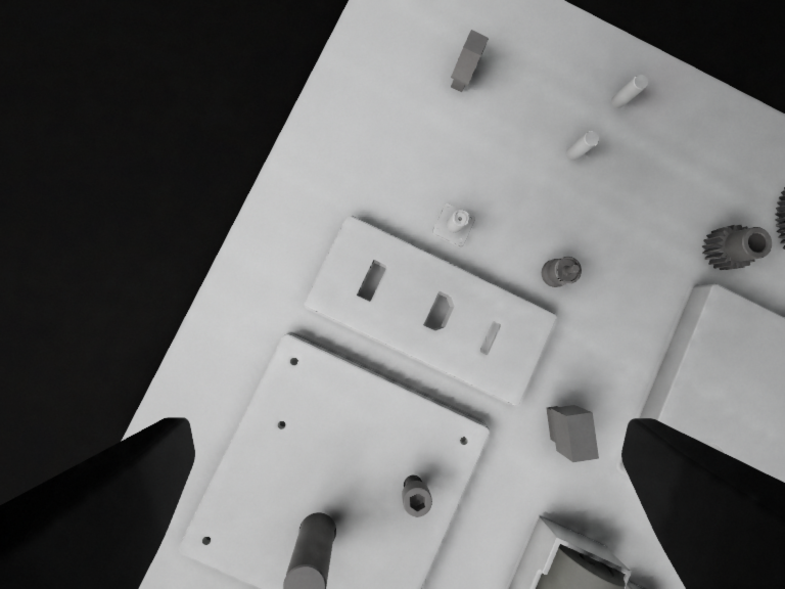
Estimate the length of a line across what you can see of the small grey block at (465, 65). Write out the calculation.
True span ≈ 2.9 cm
Opposite edges: (455, 89), (480, 33)
Span in the image = √((480 − 455)² + (89 − 33)²) = 61 px
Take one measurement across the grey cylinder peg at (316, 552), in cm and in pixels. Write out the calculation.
True span ≈ 1.5 cm
Opposite edges: (293, 549), (330, 554)
Span in the image = √((330 − 293)² + (554 − 549)²) = 37 px
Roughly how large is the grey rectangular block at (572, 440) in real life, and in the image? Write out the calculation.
True span ≈ 2.5 cm
Opposite edges: (568, 406), (576, 462)
Span in the image = √((576 − 568)² + (462 − 406)²) = 57 px
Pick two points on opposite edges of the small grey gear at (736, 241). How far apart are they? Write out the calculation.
True span ≈ 2.3 cm
Opposite edges: (736, 224), (736, 268)
Span in the image = 268 − 224 = 44 px
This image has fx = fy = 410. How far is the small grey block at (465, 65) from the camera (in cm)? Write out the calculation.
Distance from the camera = focal length × true span / span in the image = 410 × 2.9 / 61 = 19.5 cm
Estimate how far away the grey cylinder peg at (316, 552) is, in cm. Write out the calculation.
Distance from the camera = focal length × true span / span in the image = 410 × 1.5 / 37 = 16.6 cm
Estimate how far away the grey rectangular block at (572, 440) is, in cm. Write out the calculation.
Distance from the camera = focal length × true span / span in the image = 410 × 2.5 / 57 = 18.0 cm
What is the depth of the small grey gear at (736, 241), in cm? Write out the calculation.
Distance from the camera = focal length × true span / span in the image = 410 × 2.3 / 44 = 21.4 cm
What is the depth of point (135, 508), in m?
0.07
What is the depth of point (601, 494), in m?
0.21
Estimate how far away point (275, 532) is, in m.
0.19
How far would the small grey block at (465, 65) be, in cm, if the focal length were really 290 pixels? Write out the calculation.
Distance from the camera = focal length × true span / span in the image = 290 × 2.9 / 61 = 13.8 cm
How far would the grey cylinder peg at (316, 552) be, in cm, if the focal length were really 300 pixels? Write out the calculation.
Distance from the camera = focal length × true span / span in the image = 300 × 1.5 / 37 = 12.2 cm
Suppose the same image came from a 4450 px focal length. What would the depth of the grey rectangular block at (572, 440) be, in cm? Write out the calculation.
Distance from the camera = focal length × true span / span in the image = 4450 × 2.5 / 57 = 195.2 cm
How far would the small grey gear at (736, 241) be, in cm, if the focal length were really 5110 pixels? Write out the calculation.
Distance from the camera = focal length × true span / span in the image = 5110 × 2.3 / 44 = 267.1 cm
